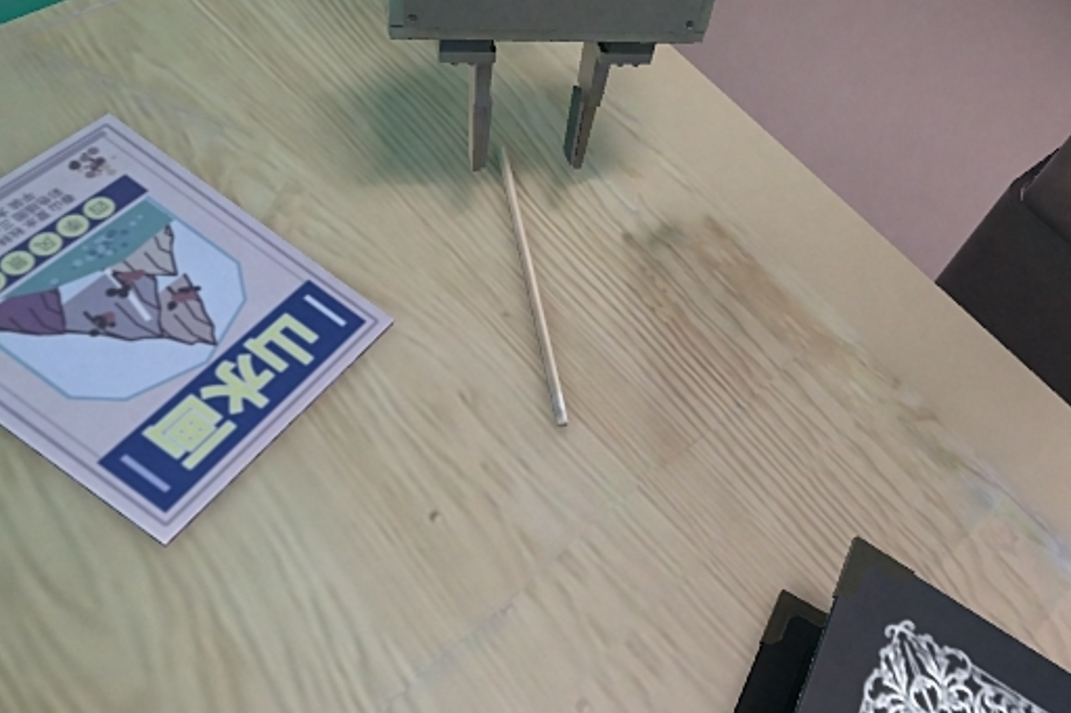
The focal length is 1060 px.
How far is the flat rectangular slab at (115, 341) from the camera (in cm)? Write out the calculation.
Physical span ≈ 16.0 cm
Edges: (34, 451), (223, 195)
Apparent span = √((223 - 34)² + (451 - 195)²) = 318 px
Distance from the camera = focal length × physical span / apparent span = 1060 × 16.0 / 318 = 53.3 cm
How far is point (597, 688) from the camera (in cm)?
46.1
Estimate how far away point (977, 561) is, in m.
0.535
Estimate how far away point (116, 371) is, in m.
0.495
